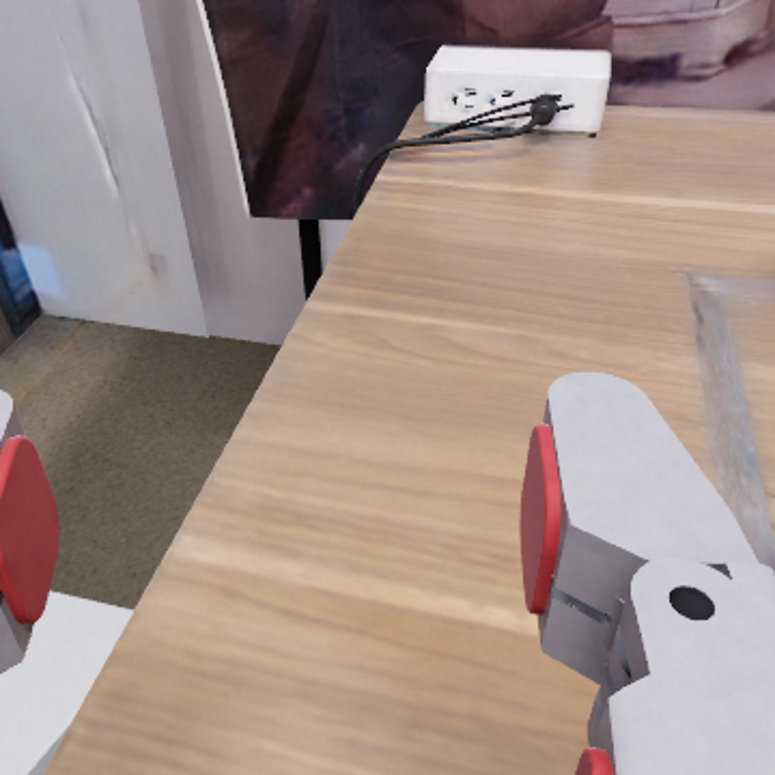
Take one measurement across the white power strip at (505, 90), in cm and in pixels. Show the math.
True span ≈ 13.8 cm
Edges: (426, 87), (606, 94)
Span in pixels = √((606 − 426)² + (94 − 87)²) = 180 px
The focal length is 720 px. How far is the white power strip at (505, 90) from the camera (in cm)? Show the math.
Depth = focal length × true span ÷ span in pixels = 720 × 13.8 ÷ 180 = 55.2 cm
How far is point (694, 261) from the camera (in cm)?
42.8
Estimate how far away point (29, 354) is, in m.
1.841
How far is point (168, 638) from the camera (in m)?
0.257
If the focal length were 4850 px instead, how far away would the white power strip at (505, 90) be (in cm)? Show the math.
Depth = focal length × true span ÷ span in pixels = 4850 × 13.8 ÷ 180 = 371.8 cm
